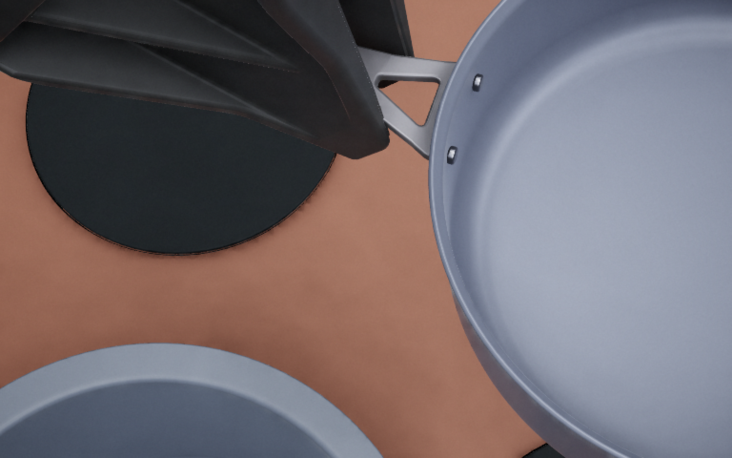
Q1. Which of these two is further from the camera: the spot at x=71, y=280, the spot at x=454, y=114?
A1. The spot at x=71, y=280 sits farther back.

Q2. Which of these two is further from the camera: the spot at x=593, y=206, the spot at x=257, y=176?
A2. The spot at x=257, y=176 sits farther back.

Q3. Which of these two is further from the camera: the spot at x=573, y=142, the spot at x=479, y=390?
A3. The spot at x=479, y=390 sits farther back.

Q4. Estimate depth: the spot at x=137, y=47. Measure in cm. Roughly is fine.
A4. The spot at x=137, y=47 sits about 21 cm away.

Q5. what is distance between the spot at x=137, y=47 and the spot at x=257, y=176
Measure in cm. Roughly is fine.
A5. Estimated: 16 cm.

